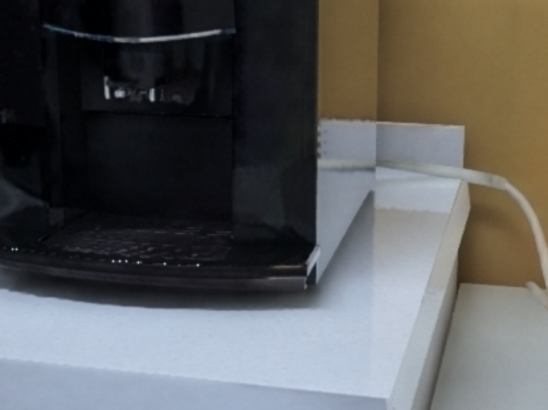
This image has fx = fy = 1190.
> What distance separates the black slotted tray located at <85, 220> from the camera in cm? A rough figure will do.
100 centimetres
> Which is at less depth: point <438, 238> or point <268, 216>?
Point <268, 216>
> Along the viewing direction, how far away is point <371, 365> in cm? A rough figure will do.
81 centimetres
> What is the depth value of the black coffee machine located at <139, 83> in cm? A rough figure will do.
90 centimetres
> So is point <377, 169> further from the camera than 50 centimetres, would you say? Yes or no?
Yes
